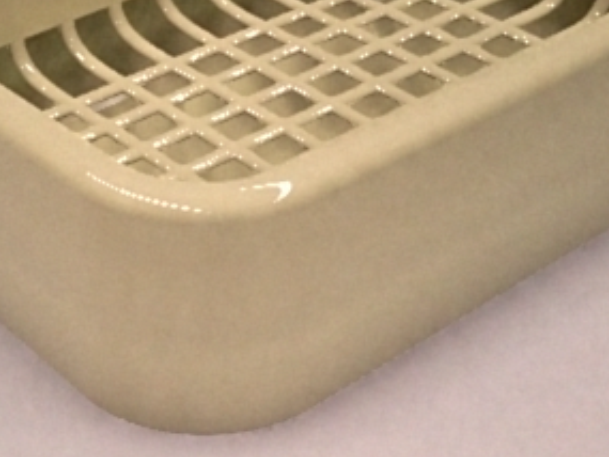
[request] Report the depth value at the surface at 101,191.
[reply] 7.0 inches.
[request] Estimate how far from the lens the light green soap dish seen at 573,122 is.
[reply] 8.4 inches.
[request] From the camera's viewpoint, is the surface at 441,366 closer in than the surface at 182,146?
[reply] Yes.
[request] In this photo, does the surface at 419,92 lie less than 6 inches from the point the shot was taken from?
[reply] No.
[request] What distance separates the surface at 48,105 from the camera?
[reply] 9.9 inches.
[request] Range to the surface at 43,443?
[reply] 7.5 inches.
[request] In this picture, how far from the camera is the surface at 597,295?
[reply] 8.6 inches.
